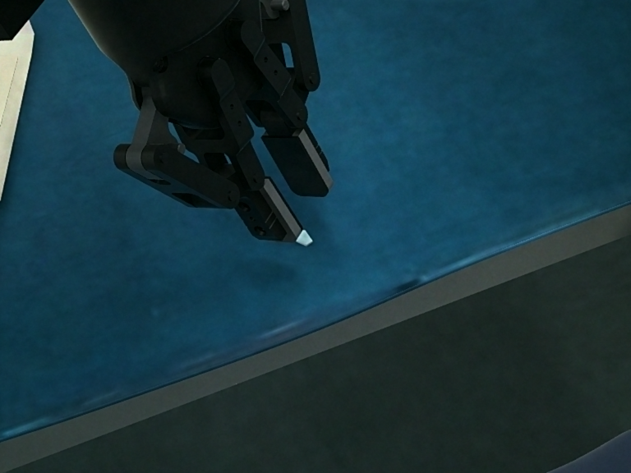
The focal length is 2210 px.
**Question:** Give me the direct distance from the spot at pixel (206,52) to the spot at pixel (162,21). Measure in inches. A rough figure will do. Leave out the unit.
**Answer:** 2

**Question:** Depth to the spot at pixel (320,152), please. Measure in inches. A rough figure will do. Leave out the unit.
**Answer:** 41

**Question:** Give me the depth of the spot at pixel (232,56). Measure in inches. A rough figure will do. Leave out the unit.
**Answer:** 39

**Question:** Is the spot at pixel (202,74) less than 60 in away from where the picture was taken? Answer yes or no.
**Answer:** yes

**Question:** At what distance from the camera does the spot at pixel (206,52) appear? Measure in inches. A rough figure will do. Leave out the unit.
**Answer:** 38

**Question:** Report the depth value at the spot at pixel (162,21). Measure in inches. A rough figure will do. Leave out the unit.
**Answer:** 37

**Question:** what is distance of the spot at pixel (279,105) to the camera
Measure in inches. A rough figure will do. Leave out the unit.
**Answer:** 40

**Question:** Tell me how far into the scene the spot at pixel (129,154) sits, measured from the camera. Measure in inches. A rough figure will do. Leave out the unit.
**Answer:** 38

